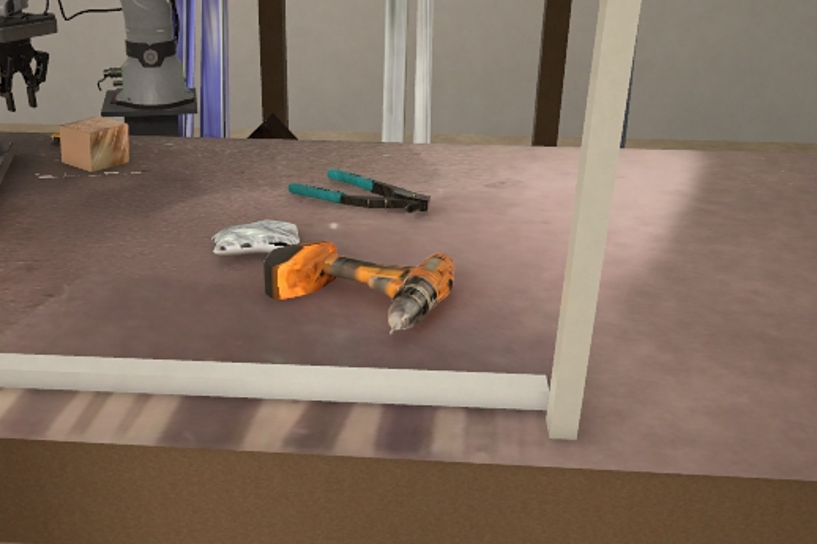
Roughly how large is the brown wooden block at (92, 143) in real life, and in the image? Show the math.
True size ≈ 13.0 cm
Endpoints: (61, 146), (127, 141)
Size in pixels = √((127 − 61)² + (146 − 141)²) = 66 px
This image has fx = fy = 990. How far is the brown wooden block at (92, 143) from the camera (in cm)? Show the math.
Distance from the camera = focal length × true size / size in pixels = 990 × 13.0 / 66 = 195.0 cm
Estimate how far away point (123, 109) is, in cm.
235.7
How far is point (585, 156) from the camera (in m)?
0.921
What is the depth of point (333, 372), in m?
1.143
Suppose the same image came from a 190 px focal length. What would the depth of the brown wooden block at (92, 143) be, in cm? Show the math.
Distance from the camera = focal length × true size / size in pixels = 190 × 13.0 / 66 = 37.4 cm
